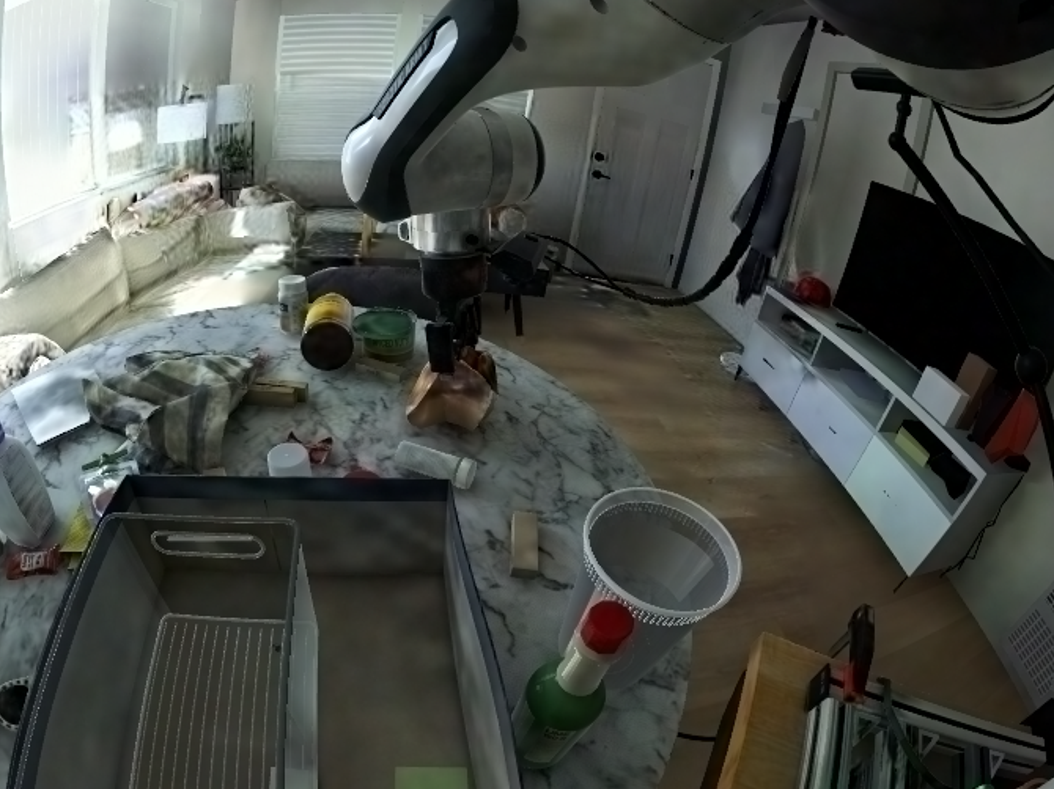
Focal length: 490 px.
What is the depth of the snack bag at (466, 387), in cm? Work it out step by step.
True span ≈ 10.1 cm
Opposite edges: (415, 386), (496, 389)
Span in pixels = sqrt((496 - 415)^2 + (389 - 386)^2) = 81 px
Distance = focal length * true span / span in pixels = 490 * 10.1 / 81 = 61.1 cm
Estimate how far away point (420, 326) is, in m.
0.873
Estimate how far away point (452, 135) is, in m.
0.345
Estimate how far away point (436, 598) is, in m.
0.407
